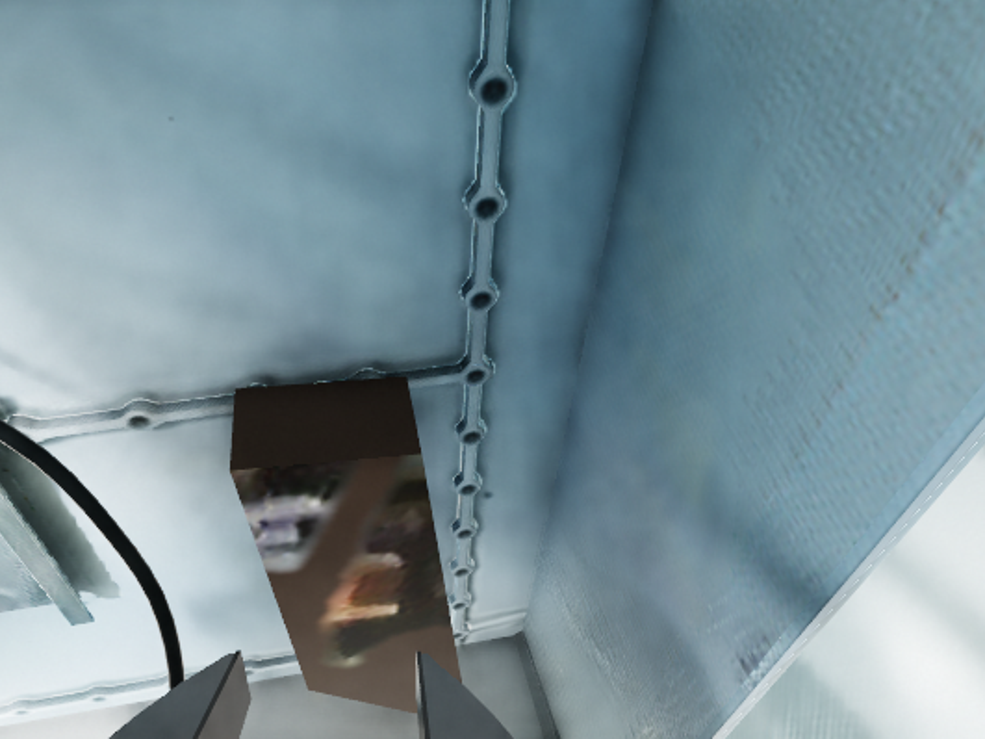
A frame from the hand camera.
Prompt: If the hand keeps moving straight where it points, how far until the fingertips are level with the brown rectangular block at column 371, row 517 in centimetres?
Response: around 3.5 centimeters

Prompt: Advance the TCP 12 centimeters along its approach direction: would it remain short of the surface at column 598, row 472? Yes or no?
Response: no

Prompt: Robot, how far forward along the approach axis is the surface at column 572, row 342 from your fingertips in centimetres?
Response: around 6.2 centimeters

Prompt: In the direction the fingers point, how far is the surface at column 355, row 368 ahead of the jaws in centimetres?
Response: around 5.5 centimeters

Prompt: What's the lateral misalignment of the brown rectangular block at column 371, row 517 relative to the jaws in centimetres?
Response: 0.4 centimeters to the right

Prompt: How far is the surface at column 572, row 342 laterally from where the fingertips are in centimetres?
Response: 4.4 centimeters to the right

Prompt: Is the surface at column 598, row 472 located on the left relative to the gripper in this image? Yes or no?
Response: no

